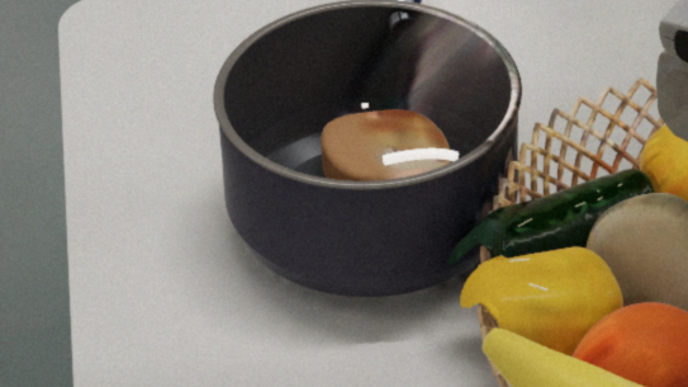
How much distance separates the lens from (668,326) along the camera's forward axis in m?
1.06

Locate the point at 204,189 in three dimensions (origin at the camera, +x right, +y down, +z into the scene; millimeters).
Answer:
(-78, -2, 1277)

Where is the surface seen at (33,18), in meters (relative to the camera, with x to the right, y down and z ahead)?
(-0.369, -0.208, 2.703)

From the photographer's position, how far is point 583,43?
4.491 feet

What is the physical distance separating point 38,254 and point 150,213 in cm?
113.6

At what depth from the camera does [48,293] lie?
7.646 feet

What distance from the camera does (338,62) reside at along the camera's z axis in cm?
127.8

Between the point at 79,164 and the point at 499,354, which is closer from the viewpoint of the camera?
the point at 499,354

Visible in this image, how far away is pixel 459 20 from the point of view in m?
1.24

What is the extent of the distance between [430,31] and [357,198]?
154mm

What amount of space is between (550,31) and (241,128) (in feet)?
0.76

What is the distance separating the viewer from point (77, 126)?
132.5 cm

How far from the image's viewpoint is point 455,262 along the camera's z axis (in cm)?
114.2

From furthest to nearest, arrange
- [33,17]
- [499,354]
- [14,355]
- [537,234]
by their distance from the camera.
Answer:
[33,17]
[14,355]
[537,234]
[499,354]

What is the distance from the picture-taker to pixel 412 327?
1.18 metres

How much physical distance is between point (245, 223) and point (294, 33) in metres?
0.12

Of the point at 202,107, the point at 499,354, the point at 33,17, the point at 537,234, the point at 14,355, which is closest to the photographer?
the point at 499,354

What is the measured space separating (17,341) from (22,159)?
29.1 centimetres

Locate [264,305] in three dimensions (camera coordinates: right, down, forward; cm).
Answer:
(-4.2, 5.9, 120.2)

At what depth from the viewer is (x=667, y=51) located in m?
1.08

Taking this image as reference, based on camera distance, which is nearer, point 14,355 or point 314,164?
point 314,164

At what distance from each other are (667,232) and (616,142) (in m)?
0.19

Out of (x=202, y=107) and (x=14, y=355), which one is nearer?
(x=202, y=107)
